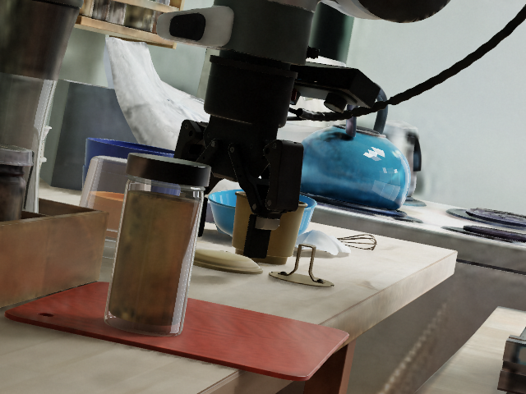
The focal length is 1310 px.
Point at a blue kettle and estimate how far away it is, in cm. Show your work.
Location: (349, 172)
Endpoints: (336, 124), (363, 204)
Size in the image = √((363 − 336)² + (204 − 124)²) = 84 px
True size ≈ 14.1 cm
Depth = focal length × true size ÷ size in the image = 1310 × 14.1 ÷ 84 = 219.9 cm
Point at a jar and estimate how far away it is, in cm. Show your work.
Location: (173, 231)
Endpoints: (141, 334), (166, 182)
Size in the image = √((166 − 141)² + (334 − 182)²) = 154 px
True size ≈ 9.1 cm
Depth = focal length × true size ÷ size in the image = 1310 × 9.1 ÷ 154 = 77.4 cm
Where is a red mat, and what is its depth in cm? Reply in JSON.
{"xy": [243, 337], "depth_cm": 81.9}
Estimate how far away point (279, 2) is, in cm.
109.4
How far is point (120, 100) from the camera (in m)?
1.582
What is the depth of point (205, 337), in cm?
79.8
